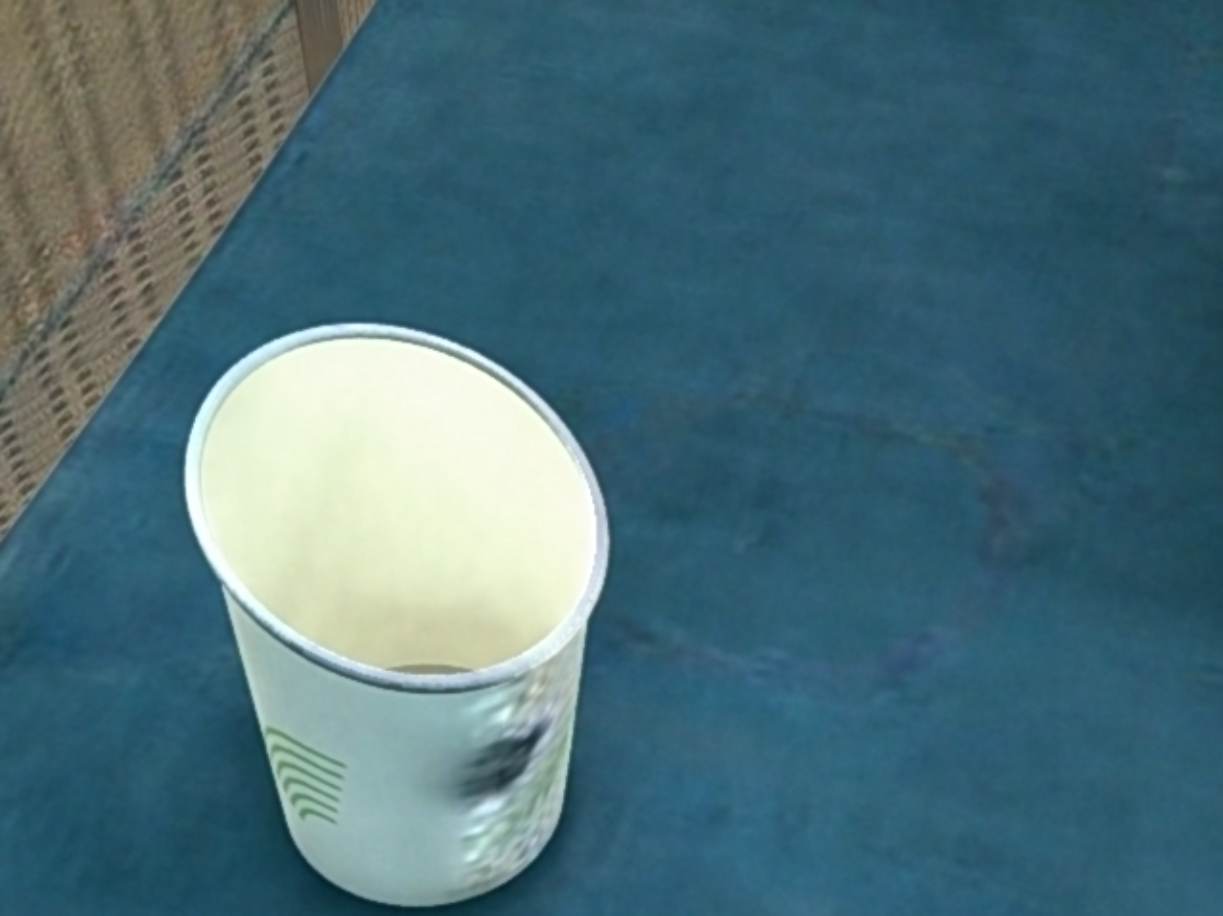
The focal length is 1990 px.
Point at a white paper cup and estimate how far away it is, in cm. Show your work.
Position in the image: (424, 533)
Opposite edges: (337, 323), (513, 876)
Apparent size = sqrt((513 - 337)^2 + (876 - 323)^2) = 580 px
Real size ≈ 10.1 cm
Distance from the camera = focal length * real size / apparent size = 1990 * 10.1 / 580 = 34.7 cm
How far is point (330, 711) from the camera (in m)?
0.309
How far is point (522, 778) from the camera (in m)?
0.334
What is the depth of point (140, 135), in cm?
121.8
